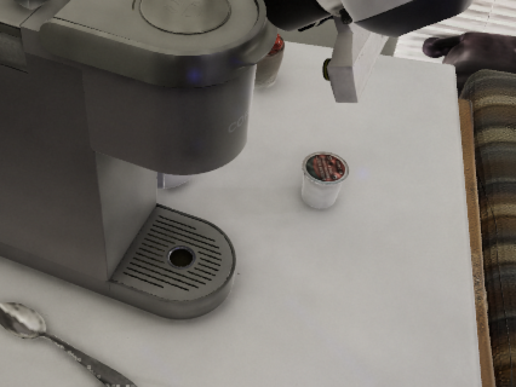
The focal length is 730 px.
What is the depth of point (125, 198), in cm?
65.3
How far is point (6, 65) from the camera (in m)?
0.53
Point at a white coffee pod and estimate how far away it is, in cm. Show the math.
Pixel: (331, 173)
Endpoints: (325, 151), (325, 207)
Size in the image = 207 - 151 = 56 px
True size ~ 6.1 cm
Depth = focal length * true size / size in the image = 730 * 6.1 / 56 = 79.5 cm
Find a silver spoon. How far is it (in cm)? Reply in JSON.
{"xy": [27, 318], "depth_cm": 67.4}
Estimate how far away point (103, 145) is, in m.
0.55
